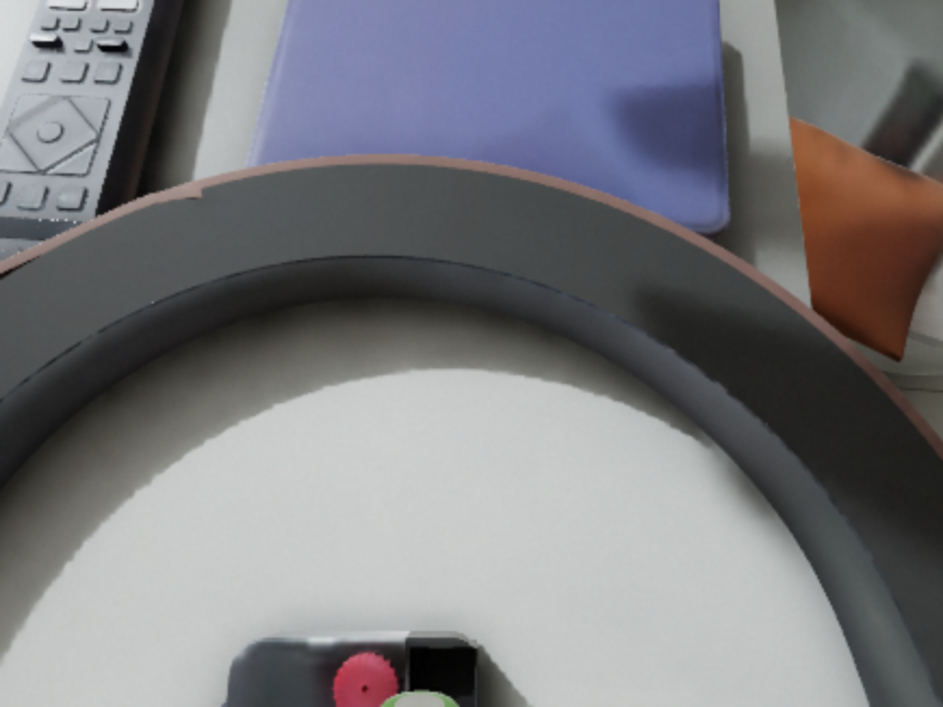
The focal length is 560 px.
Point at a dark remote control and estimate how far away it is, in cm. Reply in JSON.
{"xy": [98, 1], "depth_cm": 20.1}
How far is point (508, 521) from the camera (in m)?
0.15
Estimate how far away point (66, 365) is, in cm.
14.4
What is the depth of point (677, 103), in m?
0.19
